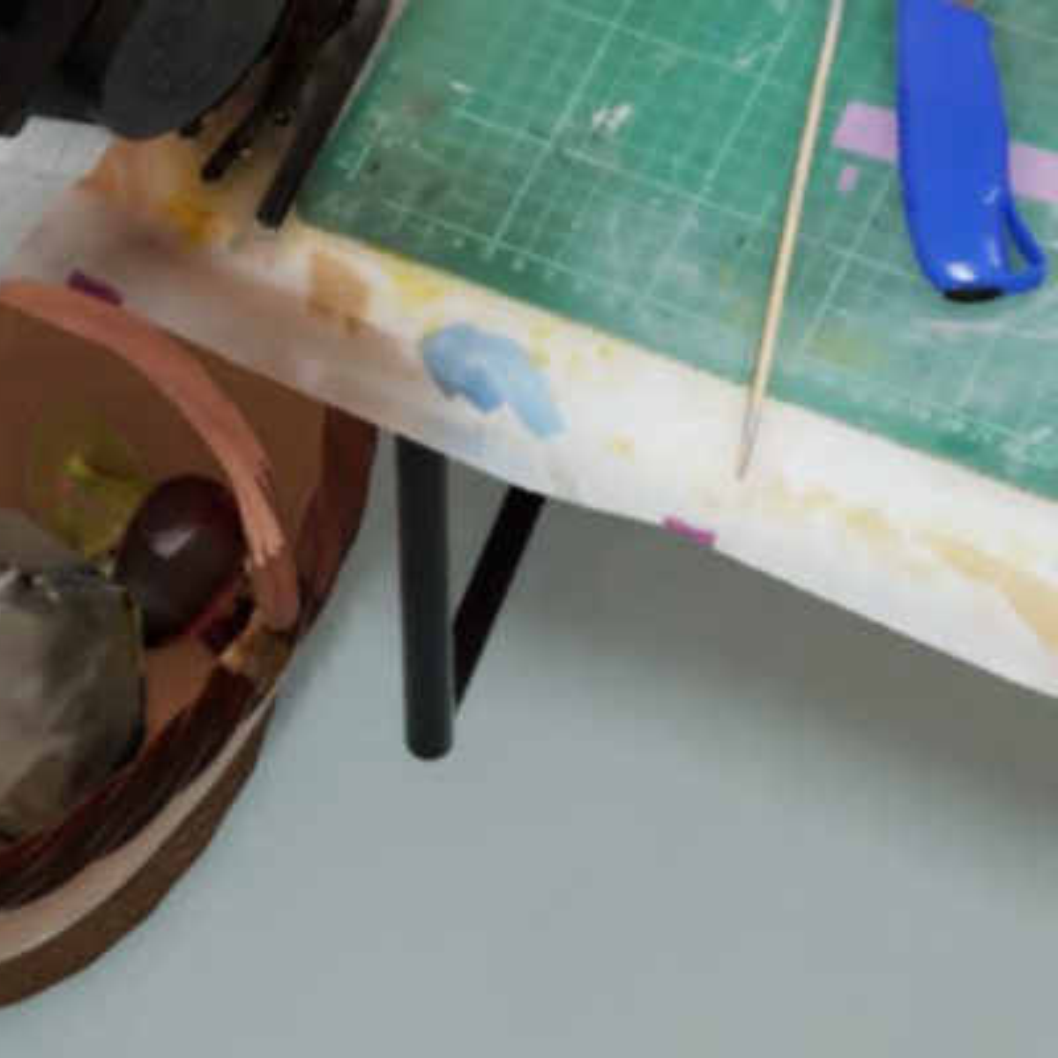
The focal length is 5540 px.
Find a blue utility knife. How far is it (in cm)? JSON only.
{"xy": [948, 46], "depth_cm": 171.0}
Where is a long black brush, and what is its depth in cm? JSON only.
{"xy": [329, 109], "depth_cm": 171.7}
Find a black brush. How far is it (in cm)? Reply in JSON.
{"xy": [289, 104], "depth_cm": 171.6}
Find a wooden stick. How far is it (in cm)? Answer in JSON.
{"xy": [808, 133], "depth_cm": 170.6}
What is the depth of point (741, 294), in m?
1.681
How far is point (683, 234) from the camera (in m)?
1.694
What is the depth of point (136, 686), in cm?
231.9
